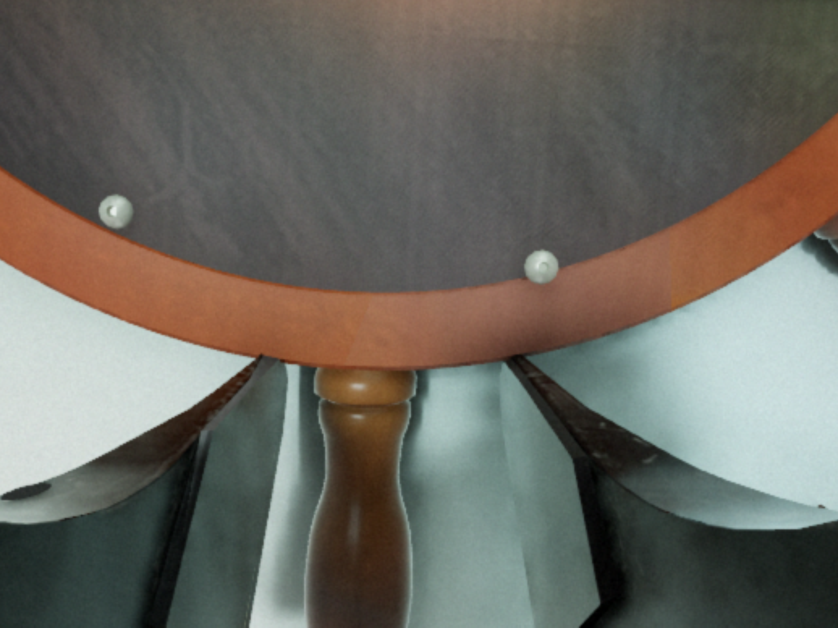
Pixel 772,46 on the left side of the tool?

no

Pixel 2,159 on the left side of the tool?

yes

